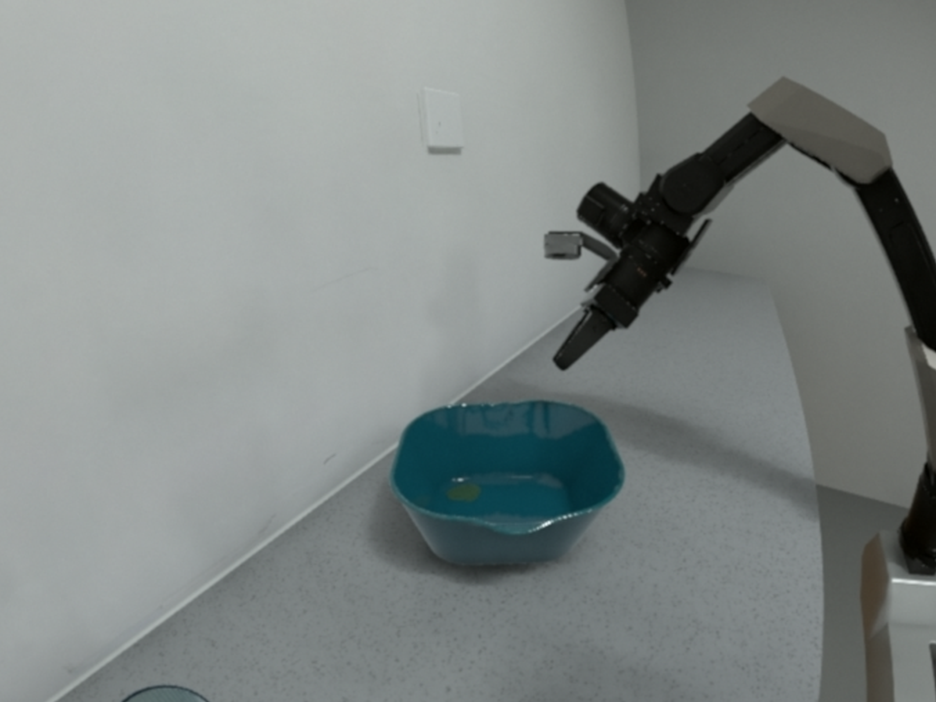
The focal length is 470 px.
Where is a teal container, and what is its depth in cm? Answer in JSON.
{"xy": [467, 483], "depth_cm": 55.2}
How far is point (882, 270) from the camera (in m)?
1.120
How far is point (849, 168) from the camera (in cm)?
24.4
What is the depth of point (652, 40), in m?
1.281
